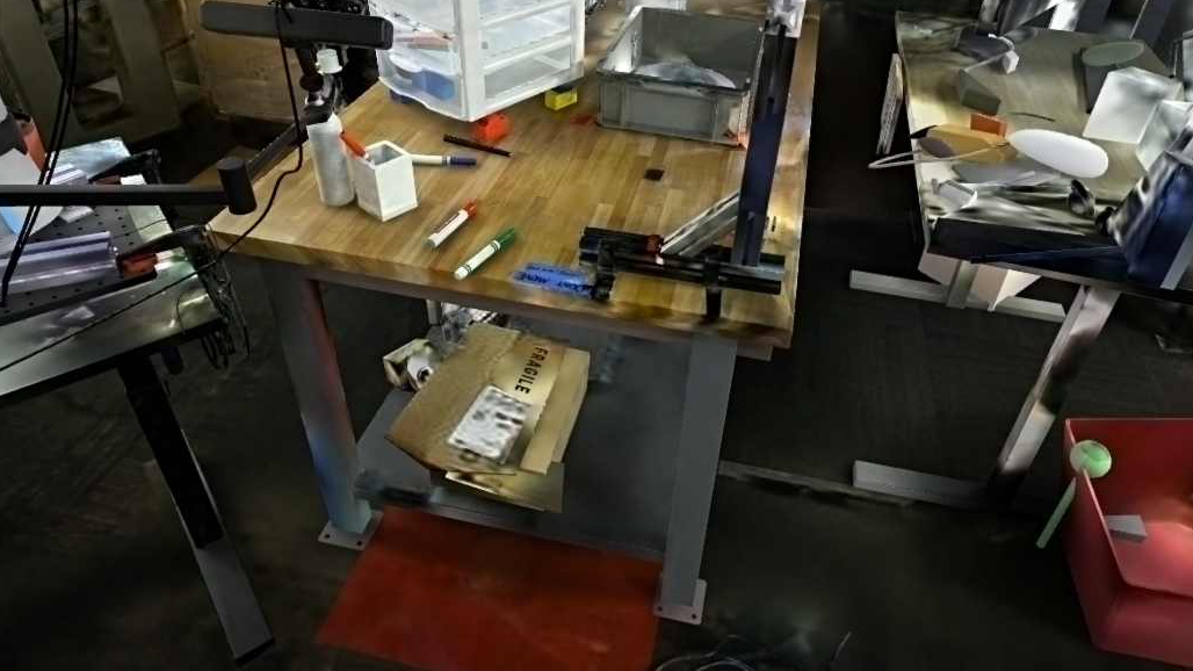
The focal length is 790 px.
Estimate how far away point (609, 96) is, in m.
1.518
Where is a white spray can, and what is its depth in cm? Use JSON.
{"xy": [329, 153], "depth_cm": 121.9}
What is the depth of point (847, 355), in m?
2.185
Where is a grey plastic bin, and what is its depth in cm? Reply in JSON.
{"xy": [725, 51], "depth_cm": 180.8}
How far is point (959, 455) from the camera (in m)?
1.916
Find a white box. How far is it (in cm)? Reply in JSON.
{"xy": [389, 178], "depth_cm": 121.9}
